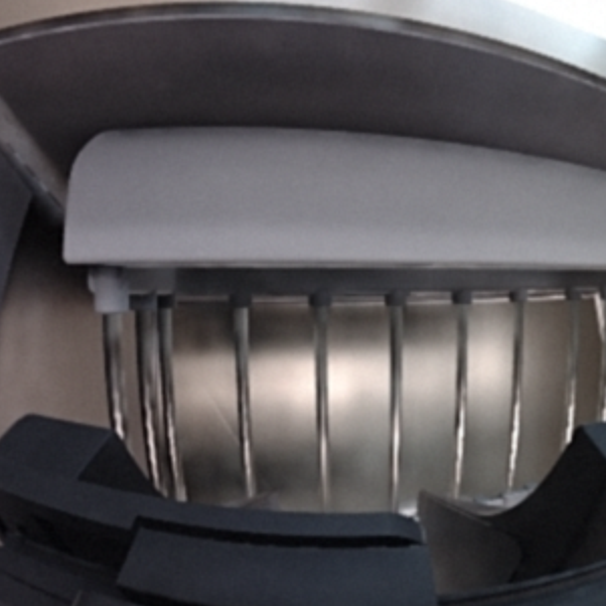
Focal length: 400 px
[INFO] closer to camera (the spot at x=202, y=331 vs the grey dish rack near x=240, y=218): grey dish rack near x=240, y=218
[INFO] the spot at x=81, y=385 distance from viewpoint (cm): 14.1
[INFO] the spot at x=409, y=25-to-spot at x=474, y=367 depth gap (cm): 19.4
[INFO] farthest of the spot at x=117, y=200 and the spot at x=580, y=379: spot at x=580, y=379
